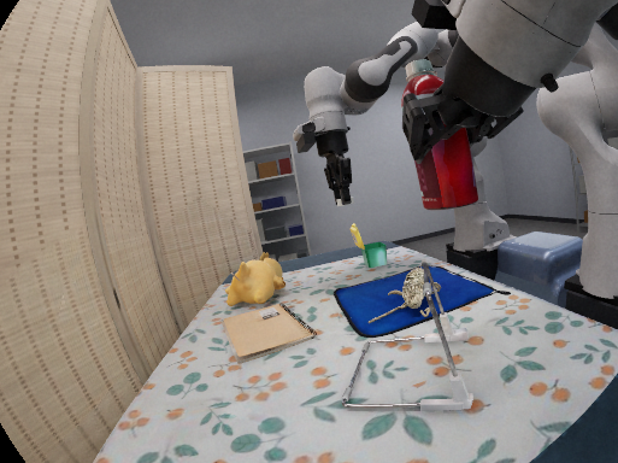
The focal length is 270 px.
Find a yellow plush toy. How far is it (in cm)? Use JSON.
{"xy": [268, 271], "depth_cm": 69.8}
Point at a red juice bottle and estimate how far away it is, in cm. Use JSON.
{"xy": [442, 162], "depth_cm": 27.8}
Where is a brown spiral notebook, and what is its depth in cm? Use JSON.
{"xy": [274, 335], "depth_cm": 46.6}
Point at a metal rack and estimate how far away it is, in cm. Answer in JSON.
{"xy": [455, 403], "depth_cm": 22.6}
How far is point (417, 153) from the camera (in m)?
0.291
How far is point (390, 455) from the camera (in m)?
0.190
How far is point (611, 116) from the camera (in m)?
0.263
